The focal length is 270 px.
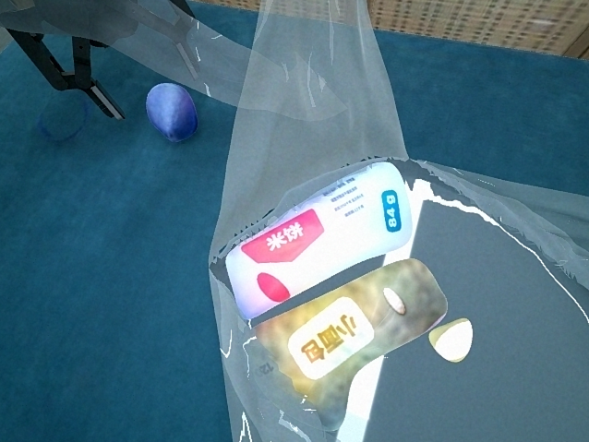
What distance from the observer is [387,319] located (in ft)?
0.615

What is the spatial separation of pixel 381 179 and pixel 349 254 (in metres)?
0.070

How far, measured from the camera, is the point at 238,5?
77.7 cm

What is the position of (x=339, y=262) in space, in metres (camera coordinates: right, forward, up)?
(0.038, 0.220, -0.035)

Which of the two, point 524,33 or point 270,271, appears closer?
point 270,271

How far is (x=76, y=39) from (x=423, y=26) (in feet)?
2.313

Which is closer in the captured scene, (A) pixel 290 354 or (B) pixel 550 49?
(A) pixel 290 354

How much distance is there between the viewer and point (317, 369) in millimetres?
185

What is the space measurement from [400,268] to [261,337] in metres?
0.118

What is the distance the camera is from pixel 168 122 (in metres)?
0.301

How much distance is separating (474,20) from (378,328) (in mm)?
736

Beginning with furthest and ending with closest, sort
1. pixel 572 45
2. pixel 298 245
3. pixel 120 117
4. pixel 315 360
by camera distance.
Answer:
pixel 572 45
pixel 120 117
pixel 298 245
pixel 315 360

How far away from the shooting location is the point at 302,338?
0.190 m

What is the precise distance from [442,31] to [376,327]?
74.1 cm

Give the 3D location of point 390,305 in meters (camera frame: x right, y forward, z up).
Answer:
(0.069, 0.190, -0.062)

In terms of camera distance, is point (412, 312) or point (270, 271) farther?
point (270, 271)

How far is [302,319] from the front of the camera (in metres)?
0.198

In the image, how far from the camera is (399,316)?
0.614ft

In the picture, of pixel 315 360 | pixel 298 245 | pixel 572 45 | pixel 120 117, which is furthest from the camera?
pixel 572 45

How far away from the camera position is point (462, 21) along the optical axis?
59.5cm

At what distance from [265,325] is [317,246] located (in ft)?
0.242

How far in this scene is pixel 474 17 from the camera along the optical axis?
581mm

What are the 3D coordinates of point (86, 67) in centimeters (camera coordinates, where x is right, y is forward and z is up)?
(-19.4, 24.8, 14.2)
